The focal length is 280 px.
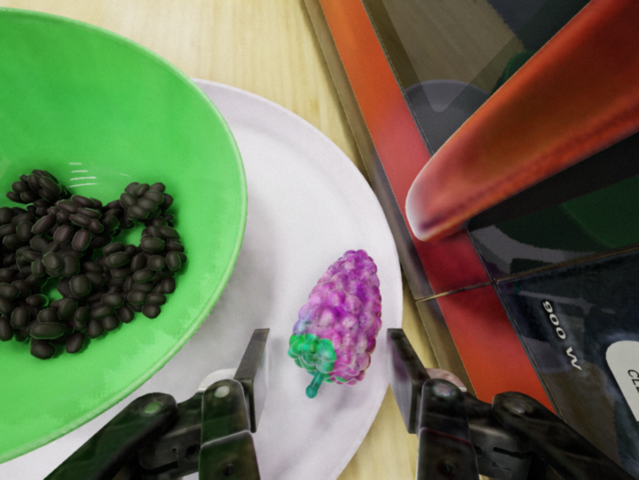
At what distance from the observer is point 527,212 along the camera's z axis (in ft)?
0.337

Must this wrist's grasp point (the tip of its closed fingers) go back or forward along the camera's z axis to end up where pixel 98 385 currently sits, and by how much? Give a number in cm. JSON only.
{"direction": "back", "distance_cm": 3.6}

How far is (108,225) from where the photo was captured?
0.142 m

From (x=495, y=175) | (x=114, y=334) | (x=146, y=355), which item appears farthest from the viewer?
(x=114, y=334)

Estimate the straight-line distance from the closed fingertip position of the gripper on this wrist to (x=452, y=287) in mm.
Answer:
67

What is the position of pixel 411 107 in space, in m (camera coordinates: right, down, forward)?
(0.047, -0.068, 0.146)

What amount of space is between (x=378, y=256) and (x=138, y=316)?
0.140 metres

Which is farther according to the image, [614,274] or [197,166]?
[197,166]

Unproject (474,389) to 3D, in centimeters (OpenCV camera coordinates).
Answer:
(7.6, 7.3, 14.0)

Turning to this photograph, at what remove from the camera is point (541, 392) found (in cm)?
11.0

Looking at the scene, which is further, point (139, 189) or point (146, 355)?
point (139, 189)

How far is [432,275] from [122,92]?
0.181 metres

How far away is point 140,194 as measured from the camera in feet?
0.476

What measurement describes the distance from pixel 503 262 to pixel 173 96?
0.161 meters

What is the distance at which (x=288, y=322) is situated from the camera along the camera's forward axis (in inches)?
6.49

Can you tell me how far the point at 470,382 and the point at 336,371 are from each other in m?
0.069

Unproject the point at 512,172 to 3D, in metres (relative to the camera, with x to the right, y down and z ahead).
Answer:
(0.046, -0.016, 0.068)

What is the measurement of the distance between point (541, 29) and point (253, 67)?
0.198 meters

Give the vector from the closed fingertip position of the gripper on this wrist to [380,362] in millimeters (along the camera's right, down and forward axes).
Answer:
(30, 19, 21)

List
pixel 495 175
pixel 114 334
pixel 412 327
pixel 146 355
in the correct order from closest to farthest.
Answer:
pixel 495 175
pixel 146 355
pixel 114 334
pixel 412 327

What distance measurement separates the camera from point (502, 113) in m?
0.067

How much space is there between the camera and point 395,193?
6.64 inches

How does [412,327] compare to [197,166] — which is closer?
[197,166]

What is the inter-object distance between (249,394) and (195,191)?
0.106 metres

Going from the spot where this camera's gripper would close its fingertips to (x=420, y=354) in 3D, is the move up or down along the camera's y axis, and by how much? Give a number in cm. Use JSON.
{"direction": "down", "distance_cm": 2.5}

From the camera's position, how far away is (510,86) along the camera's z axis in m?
0.065

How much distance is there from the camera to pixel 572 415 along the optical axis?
0.100 metres
